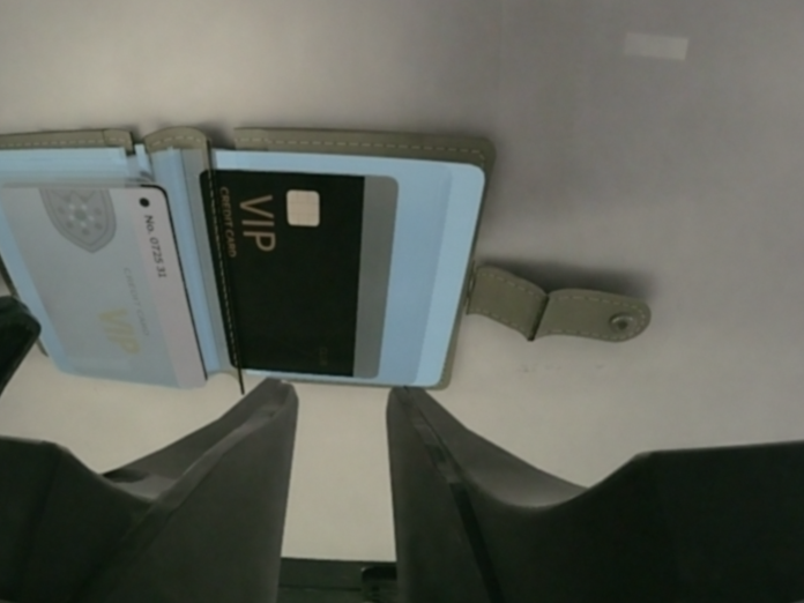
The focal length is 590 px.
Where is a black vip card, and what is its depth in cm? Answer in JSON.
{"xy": [305, 261], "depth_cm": 17.5}
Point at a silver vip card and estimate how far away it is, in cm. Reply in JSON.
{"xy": [183, 348], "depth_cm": 19.3}
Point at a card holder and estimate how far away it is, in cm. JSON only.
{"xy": [96, 265], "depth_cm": 16.9}
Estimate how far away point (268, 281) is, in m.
0.182
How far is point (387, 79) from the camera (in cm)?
13.8
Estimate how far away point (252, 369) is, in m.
0.214
